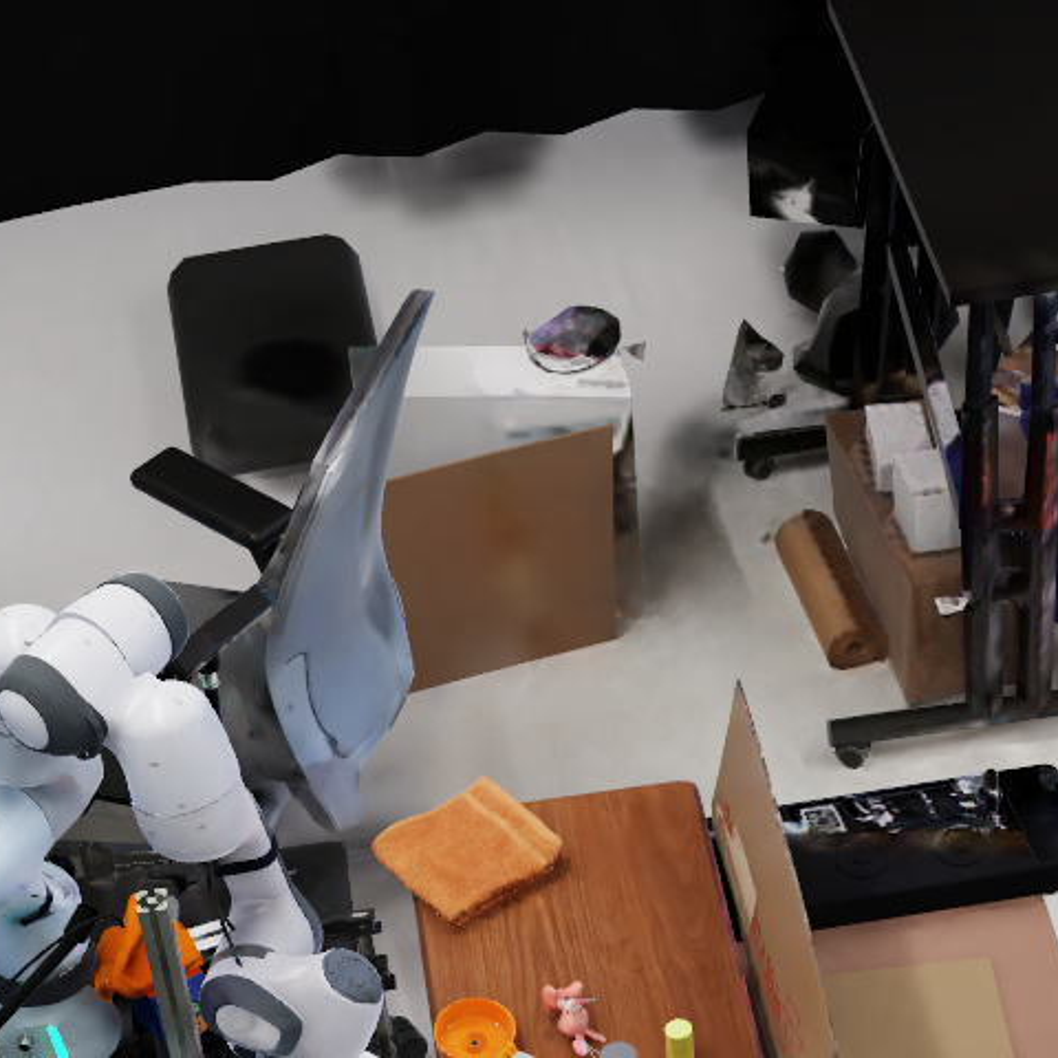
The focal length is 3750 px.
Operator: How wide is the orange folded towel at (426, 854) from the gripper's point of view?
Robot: 0.17 m.
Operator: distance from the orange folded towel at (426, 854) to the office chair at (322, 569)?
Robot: 0.48 m.
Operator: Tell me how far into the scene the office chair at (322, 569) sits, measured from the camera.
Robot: 4.67 m.
